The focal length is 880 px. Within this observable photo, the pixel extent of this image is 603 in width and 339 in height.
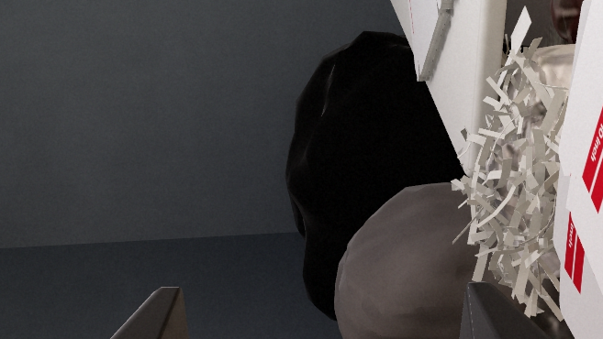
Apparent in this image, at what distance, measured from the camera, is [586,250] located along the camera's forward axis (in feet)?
2.459

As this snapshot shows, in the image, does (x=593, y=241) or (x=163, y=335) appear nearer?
(x=163, y=335)

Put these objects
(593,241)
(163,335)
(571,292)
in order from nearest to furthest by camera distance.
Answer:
(163,335)
(593,241)
(571,292)

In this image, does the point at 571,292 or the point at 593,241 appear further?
the point at 571,292

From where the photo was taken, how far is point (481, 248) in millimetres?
1594

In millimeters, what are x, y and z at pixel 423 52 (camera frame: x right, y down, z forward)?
(267, -255, 1919)

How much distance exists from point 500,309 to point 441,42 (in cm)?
177.9

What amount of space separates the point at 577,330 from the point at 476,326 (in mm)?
743

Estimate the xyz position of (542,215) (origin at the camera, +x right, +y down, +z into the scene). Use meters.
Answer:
(0.382, 0.073, 1.381)

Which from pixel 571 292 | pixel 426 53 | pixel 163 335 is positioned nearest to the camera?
pixel 163 335

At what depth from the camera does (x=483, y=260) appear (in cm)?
158.0

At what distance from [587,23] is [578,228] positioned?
17.8cm

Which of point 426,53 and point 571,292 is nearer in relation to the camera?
point 571,292

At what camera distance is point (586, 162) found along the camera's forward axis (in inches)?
28.82

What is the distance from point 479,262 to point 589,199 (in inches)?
34.04

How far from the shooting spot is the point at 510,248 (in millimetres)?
1465

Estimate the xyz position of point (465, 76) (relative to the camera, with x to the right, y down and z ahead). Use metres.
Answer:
(0.306, -0.173, 1.635)

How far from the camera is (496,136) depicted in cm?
146.8

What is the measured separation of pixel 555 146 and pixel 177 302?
127.5 cm

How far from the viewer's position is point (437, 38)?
5.968 feet

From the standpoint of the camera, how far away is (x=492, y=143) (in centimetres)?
150.0

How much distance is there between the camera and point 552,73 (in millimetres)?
1387

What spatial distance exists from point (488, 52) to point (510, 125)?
14.9 centimetres
